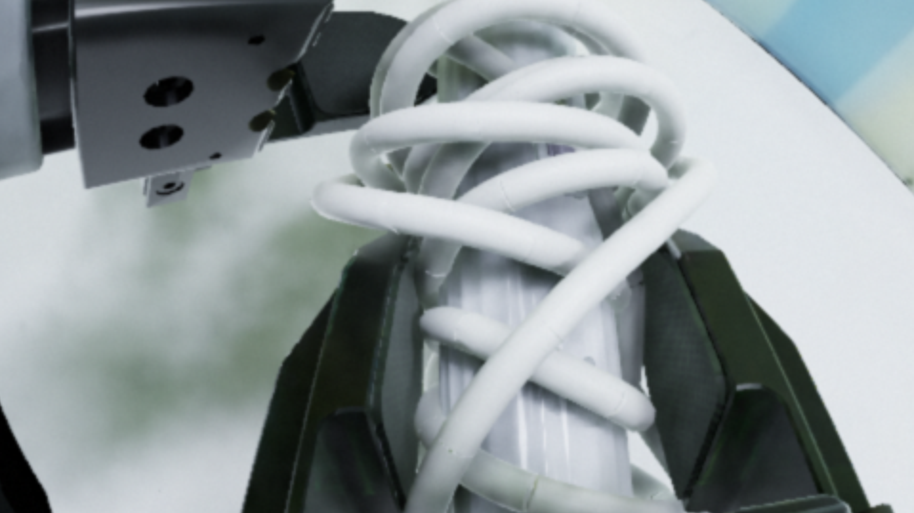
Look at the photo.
What's the along-axis gap between the gripper tips and point [50, 172]? I need it in m. -> 0.06
What's the horizontal offset of point [867, 277] from the tool tip in this view? I need it in m. -> 0.17 to the right
Should the TCP slide left or right to align with point [50, 172]? -> left
